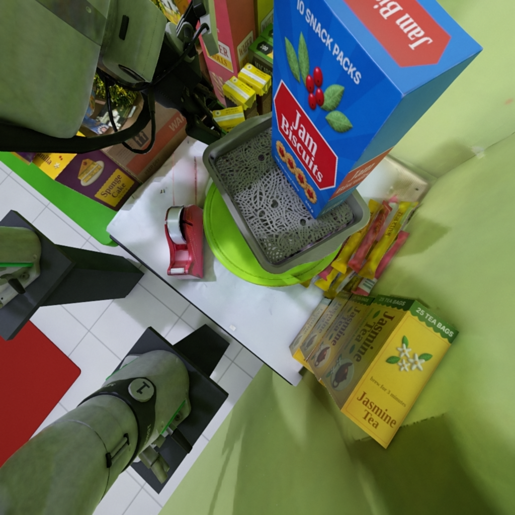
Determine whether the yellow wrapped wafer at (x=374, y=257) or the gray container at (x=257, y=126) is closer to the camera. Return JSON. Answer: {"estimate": "gray container"}
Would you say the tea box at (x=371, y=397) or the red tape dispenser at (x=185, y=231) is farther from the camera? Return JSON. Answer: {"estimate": "red tape dispenser"}
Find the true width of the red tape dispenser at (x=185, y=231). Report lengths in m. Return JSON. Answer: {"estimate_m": 0.08}
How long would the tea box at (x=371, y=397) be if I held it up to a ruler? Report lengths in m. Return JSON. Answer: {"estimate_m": 0.14}
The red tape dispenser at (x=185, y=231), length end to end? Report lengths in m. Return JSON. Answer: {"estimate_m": 0.16}
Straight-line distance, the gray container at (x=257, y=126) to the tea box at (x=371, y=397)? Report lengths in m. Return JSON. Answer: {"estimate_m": 0.40}
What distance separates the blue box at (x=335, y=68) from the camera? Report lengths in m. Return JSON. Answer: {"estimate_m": 0.13}
